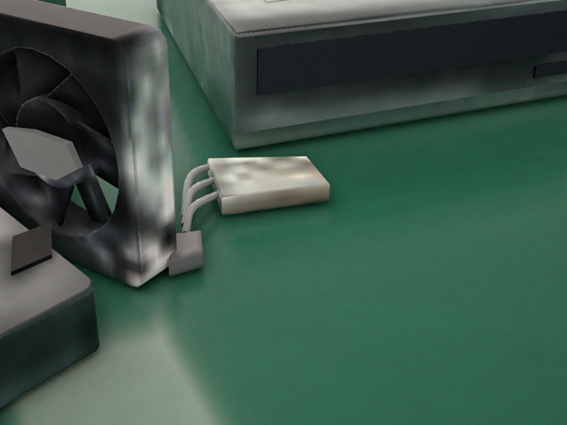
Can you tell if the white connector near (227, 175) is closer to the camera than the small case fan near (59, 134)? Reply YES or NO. NO
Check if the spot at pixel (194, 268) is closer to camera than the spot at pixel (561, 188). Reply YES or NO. YES
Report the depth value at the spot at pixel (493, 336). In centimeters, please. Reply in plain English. Approximately 18.8 centimetres.
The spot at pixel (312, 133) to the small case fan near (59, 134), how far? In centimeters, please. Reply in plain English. Looks like 11.1 centimetres.
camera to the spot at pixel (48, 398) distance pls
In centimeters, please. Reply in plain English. Depth: 16.5 centimetres.
